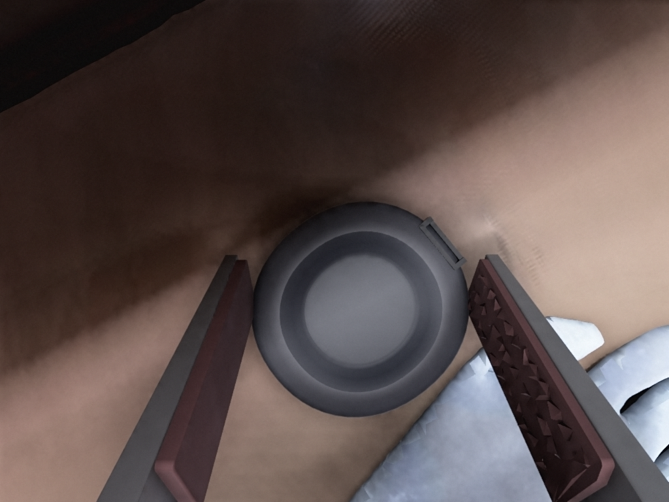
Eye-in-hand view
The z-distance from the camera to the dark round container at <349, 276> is 101 millimeters.
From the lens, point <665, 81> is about 115 millimeters away.
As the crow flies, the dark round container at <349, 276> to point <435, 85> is 77 millimeters.
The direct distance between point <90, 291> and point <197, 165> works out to 59 millimeters.
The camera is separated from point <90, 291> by 119 millimeters.
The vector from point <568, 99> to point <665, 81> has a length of 33 millimeters.
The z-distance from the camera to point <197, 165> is 120 millimeters.
